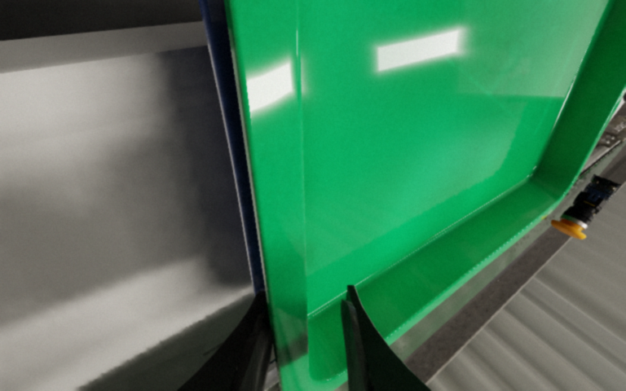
Question: How far off is the yellow push button switch at pixel (575, 217) from whoever took this picture, in centimetres?
Answer: 35.9 centimeters.

Question: Could you estimate how far the point at (553, 197) is from the camera, in centimetres?
Answer: 26.7 centimeters.

Question: Is the point at (563, 344) or is the point at (211, 359) the farther one from the camera?
Answer: The point at (563, 344).

